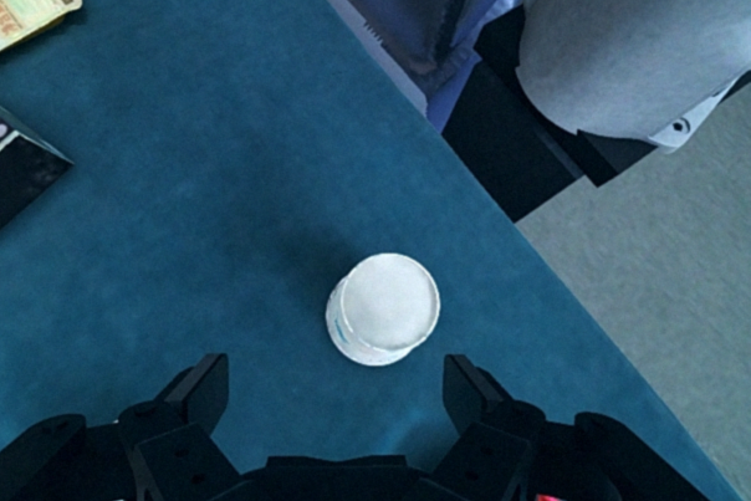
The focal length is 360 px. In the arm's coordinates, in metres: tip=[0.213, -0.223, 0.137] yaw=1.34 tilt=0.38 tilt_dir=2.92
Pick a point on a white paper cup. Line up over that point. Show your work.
White paper cup: at (359, 321)
Spot straight below the gripper: (337, 360)
Error right in the picture ≈ 0.011 m
Error up in the picture ≈ 0.022 m
Picture right, in the arm's axes = (cos(yaw), sin(yaw)) = (cos(1.34), sin(1.34)) = (0.229, 0.973)
Picture up, in the arm's axes = (-sin(yaw), cos(yaw)) = (-0.973, 0.229)
Move = error right × picture right + error up × picture up = 0.011 × (0.229, 0.973) + 0.022 × (-0.973, 0.229) = (-0.019, 0.016) m
Goal = tip + move = (0.213, -0.223) + (-0.019, 0.016) = (0.194, -0.207) m
Distance to move = √((-0.019)² + 0.016²) = 0.025 m
Lined up before moving (within 0.02 m)? 0.025 ≥ 0.02, so no
